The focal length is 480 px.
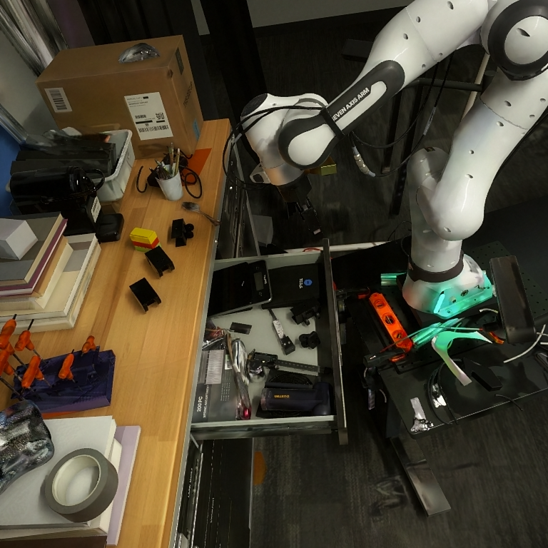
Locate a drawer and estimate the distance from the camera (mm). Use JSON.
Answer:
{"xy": [237, 237], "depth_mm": 1692}

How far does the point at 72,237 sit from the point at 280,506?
1167 millimetres

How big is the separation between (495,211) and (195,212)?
3.077ft

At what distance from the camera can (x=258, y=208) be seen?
2.888 m

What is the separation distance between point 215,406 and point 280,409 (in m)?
0.153

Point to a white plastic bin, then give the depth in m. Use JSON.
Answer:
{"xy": [112, 188], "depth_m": 1.377}

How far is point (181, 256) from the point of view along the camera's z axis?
1.289m

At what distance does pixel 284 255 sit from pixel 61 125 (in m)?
0.872

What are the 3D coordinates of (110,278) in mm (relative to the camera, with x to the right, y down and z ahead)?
(-434, 12, 1268)

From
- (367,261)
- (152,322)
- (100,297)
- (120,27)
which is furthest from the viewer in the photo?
(120,27)

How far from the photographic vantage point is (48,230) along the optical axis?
1178 millimetres

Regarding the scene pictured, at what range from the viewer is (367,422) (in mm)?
1879

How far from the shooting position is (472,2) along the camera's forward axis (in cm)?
76.2

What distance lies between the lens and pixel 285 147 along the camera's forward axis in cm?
89.0

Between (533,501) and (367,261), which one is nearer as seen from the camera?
(367,261)

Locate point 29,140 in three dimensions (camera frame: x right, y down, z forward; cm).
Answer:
(-72.1, -39.3, 140.8)

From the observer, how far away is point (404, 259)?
1432mm

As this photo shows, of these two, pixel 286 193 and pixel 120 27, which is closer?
pixel 286 193

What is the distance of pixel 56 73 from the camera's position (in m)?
1.480
